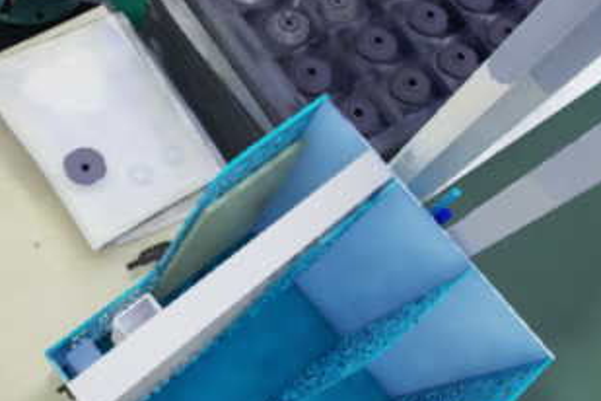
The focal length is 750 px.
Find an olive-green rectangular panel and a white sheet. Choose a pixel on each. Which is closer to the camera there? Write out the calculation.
Olive-green rectangular panel: pixel (253, 195), depth ≈ 62.8 cm
White sheet: pixel (100, 65), depth ≈ 81.3 cm
Comparison: 62.8 < 81.3
Answer: olive-green rectangular panel
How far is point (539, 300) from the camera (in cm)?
87.7
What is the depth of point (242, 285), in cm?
46.6
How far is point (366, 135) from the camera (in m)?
0.686
